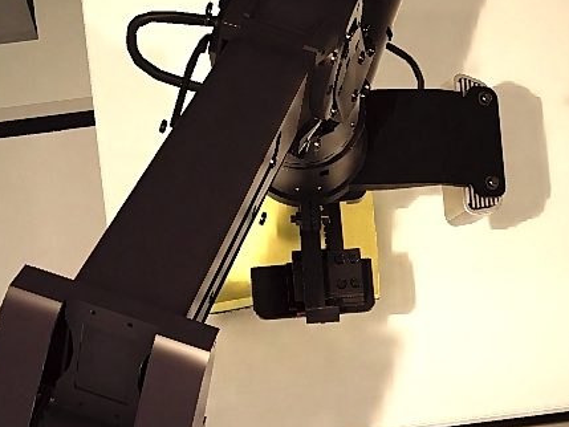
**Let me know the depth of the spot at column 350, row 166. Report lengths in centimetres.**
~144 centimetres

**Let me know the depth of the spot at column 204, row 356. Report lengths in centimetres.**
~112 centimetres

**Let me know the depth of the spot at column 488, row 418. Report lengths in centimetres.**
~161 centimetres

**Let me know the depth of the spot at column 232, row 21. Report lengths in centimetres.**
~128 centimetres

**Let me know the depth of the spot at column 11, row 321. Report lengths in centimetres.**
~113 centimetres

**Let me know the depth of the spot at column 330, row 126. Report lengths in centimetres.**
~136 centimetres

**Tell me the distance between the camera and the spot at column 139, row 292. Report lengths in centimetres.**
~115 centimetres

